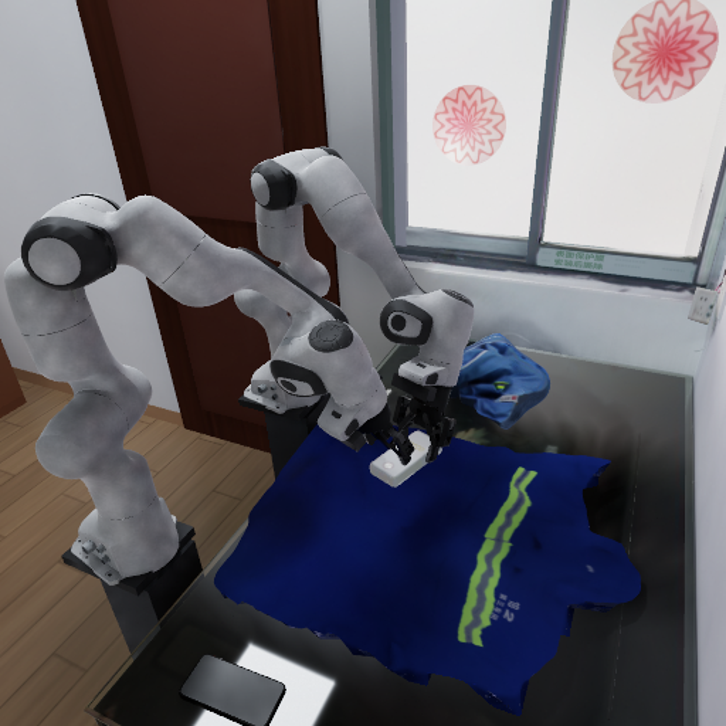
The range from the camera to the dark blue work jacket at column 445, row 565 is 113 centimeters.
From where the picture was taken, the white wall sockets at column 701, row 304 is about 152 centimeters away.
The distance from the camera to the surface at column 421, row 511 is 126 centimeters.
When the surface at column 185, row 226 and the surface at column 488, row 601 are compared by camera distance, the farther is the surface at column 488, row 601.
The camera sees the black rectangular slab at column 261, row 696 at a depth of 93 centimeters.
Between the surface at column 291, row 210 and the surface at column 550, row 563, the greater distance from the camera belongs to the surface at column 291, row 210.
